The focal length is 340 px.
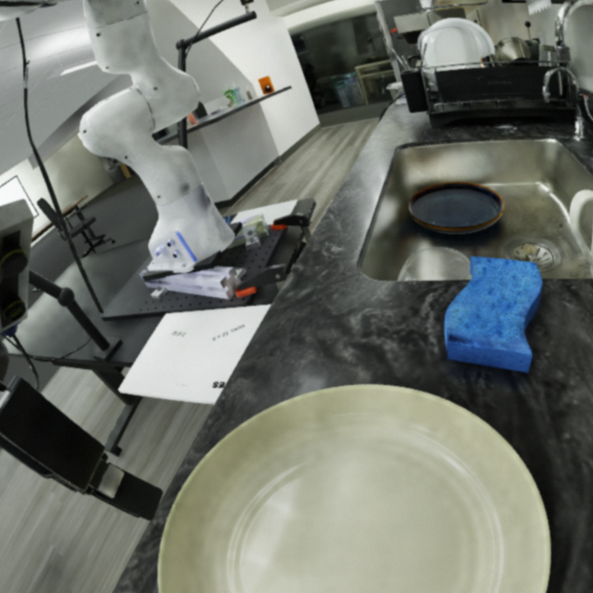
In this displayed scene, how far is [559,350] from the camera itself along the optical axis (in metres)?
0.21

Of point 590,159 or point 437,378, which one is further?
point 590,159

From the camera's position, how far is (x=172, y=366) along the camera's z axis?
53.8cm

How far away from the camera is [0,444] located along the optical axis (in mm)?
117

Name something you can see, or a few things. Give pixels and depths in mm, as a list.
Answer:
- blue sponge (473,327): 237 mm
- black dish rack (480,84): 631 mm
- dark blue round plate (436,200): 711 mm

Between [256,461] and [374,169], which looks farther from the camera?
[374,169]

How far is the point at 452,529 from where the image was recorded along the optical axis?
0.485ft

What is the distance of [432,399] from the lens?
193 mm

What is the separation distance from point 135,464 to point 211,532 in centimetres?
140.6

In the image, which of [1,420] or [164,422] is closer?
[1,420]

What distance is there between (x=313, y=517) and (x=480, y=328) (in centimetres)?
18.3

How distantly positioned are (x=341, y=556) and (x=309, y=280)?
298 mm

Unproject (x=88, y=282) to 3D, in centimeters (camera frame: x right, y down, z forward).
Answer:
(-43.2, -2.8, 60.6)

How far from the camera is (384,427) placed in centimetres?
21.4

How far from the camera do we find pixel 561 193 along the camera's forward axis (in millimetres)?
567

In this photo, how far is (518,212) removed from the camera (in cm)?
61.5

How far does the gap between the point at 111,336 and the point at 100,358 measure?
0.279 ft

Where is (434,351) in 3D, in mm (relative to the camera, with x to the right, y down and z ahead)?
(114, 46, 262)
